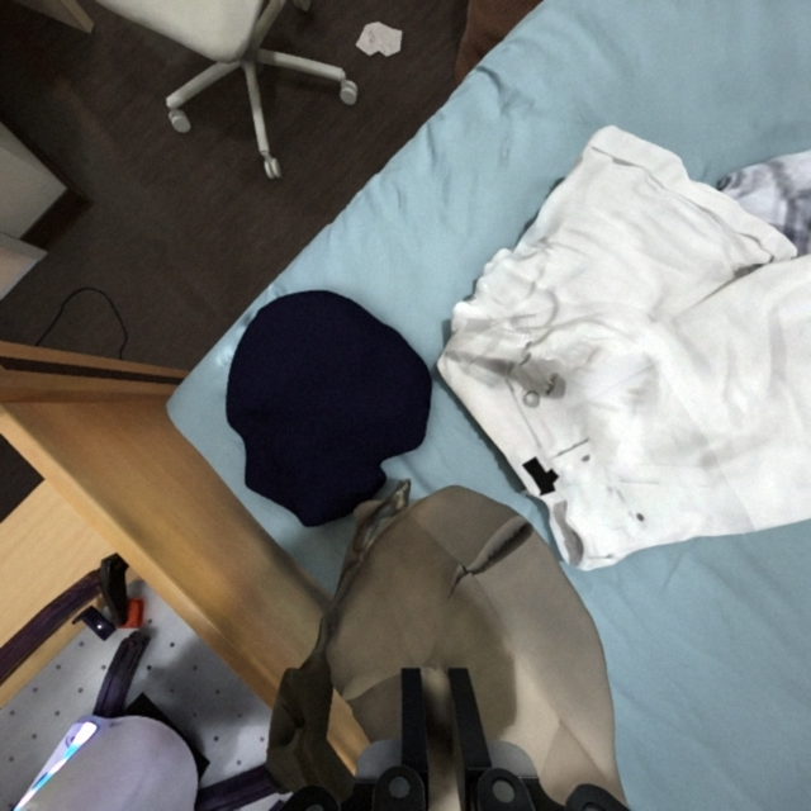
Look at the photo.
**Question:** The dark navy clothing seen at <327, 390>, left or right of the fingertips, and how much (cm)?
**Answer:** 9.7 cm to the left

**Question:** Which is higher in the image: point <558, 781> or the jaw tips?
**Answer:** the jaw tips

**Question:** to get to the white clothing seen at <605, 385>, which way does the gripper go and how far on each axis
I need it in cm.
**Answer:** 19.5 cm to the right / 13.5 cm up / 22.6 cm forward

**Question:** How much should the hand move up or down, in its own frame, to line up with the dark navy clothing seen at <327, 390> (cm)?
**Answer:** 13.2 cm up

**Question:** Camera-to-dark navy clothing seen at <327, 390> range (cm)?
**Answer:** roughly 38.3 cm

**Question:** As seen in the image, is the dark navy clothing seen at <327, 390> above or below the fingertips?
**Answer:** above

